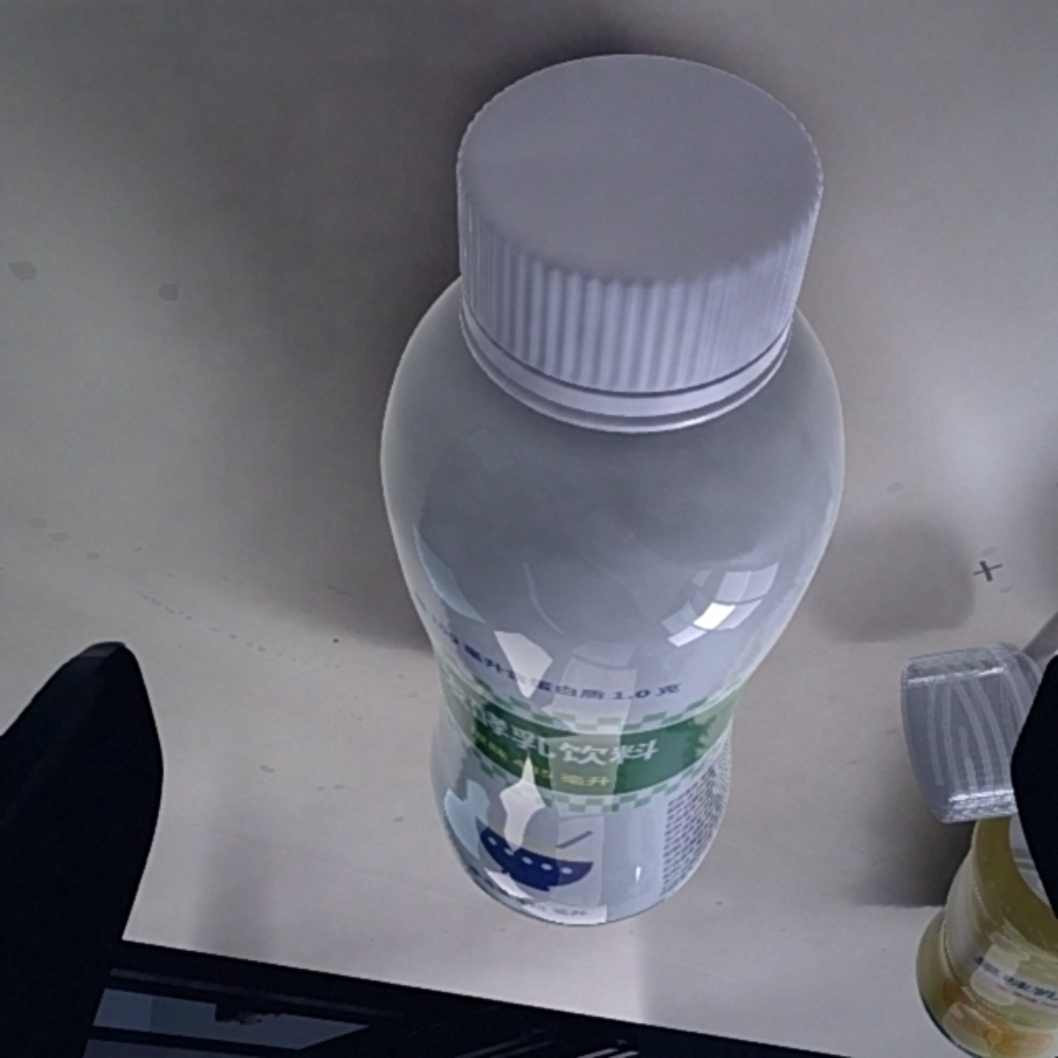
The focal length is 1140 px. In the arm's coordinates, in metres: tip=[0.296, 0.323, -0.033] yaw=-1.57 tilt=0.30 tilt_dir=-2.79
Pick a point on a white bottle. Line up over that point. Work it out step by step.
White bottle: pixel (584, 741)
Going straight down, the gripper lands at: (576, 614)
Gap right in the image ≈ 0.002 m
Gap up in the image ≈ -0.039 m
Image right, in the arm's axes = (cos(yaw), sin(yaw)) = (cos(-1.57), sin(-1.57)) = (0.001, -1.000)
Image up, in the arm's axes = (-sin(yaw), cos(yaw)) = (1.000, 0.001)
Move = gap right × image right + gap up × image up = 0.002 × (0.001, -1.000) + (-0.039) × (1.000, 0.001) = (-0.039, -0.002) m
Goal = tip + move = (0.296, 0.323) + (-0.039, -0.002) = (0.257, 0.321) m
Distance to move = √((-0.039)² + (-0.002)²) = 0.039 m
Lined up before moving (within 0.02 m)? 0.039 ≥ 0.02, so no
